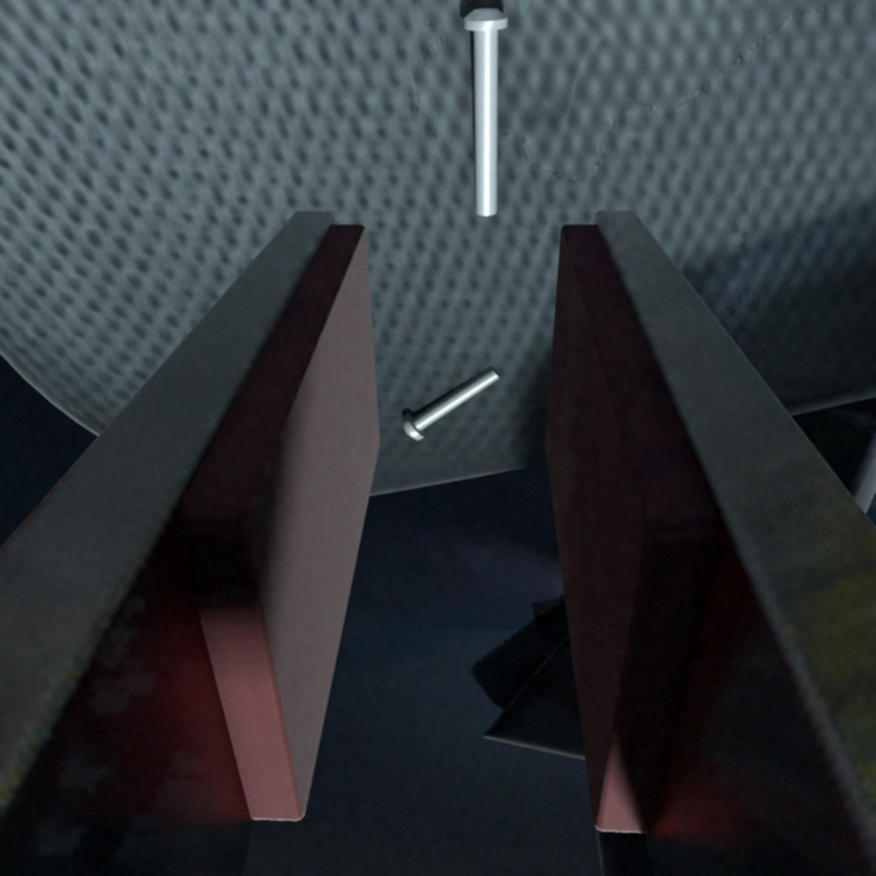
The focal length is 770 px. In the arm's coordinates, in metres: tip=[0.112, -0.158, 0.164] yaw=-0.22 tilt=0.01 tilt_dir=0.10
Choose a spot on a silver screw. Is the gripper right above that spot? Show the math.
Silver screw: pixel (488, 62)
Going straight down, the gripper lands at: (466, 145)
Gap right in the picture: about 0.004 m
Gap up in the picture: about 0.015 m
Picture right, in the arm's axes = (cos(yaw), sin(yaw)) = (cos(-0.22), sin(-0.22)) = (0.976, -0.218)
Picture up, in the arm's axes = (-sin(yaw), cos(yaw)) = (0.218, 0.976)
Move = gap right * picture right + gap up * picture up = 0.004 * (0.976, -0.218) + 0.015 * (0.218, 0.976) = (0.007, 0.014) m
Goal = tip + move = (0.112, -0.158) + (0.007, 0.014) = (0.119, -0.144) m
Length of the move = sqrt(0.007^2 + 0.014^2) = 0.016 m
Lined up (within 0.02 m)? 0.016 < 0.02, so yes
